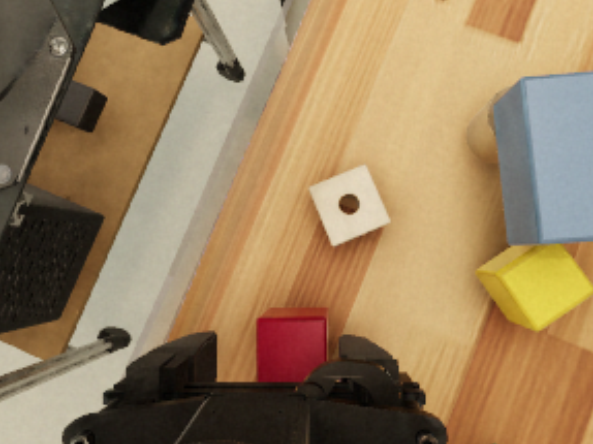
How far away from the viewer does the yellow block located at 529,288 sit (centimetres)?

15.9 cm

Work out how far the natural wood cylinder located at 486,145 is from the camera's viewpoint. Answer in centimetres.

17.6 cm

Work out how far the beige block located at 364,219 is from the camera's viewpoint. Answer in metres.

0.184 m

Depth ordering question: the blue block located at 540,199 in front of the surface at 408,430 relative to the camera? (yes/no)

no

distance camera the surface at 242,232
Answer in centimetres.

20.4 cm

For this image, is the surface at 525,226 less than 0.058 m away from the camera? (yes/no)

no

